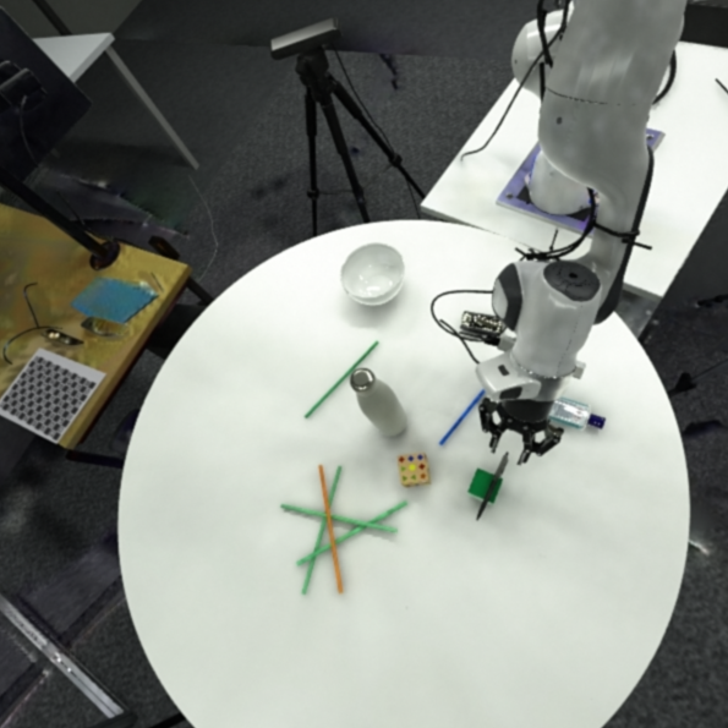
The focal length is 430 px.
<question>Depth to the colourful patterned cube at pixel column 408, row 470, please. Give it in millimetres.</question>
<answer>821 millimetres</answer>
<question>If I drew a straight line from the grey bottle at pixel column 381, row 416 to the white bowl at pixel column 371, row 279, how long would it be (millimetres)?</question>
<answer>423 millimetres</answer>
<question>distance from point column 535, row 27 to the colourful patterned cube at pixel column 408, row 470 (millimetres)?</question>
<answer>785 millimetres</answer>
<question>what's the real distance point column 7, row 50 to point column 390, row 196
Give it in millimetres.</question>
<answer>1467 millimetres</answer>
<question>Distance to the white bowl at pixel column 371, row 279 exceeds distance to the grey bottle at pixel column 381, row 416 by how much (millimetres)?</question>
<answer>293 millimetres</answer>
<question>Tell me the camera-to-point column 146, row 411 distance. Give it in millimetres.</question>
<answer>1105 millimetres</answer>
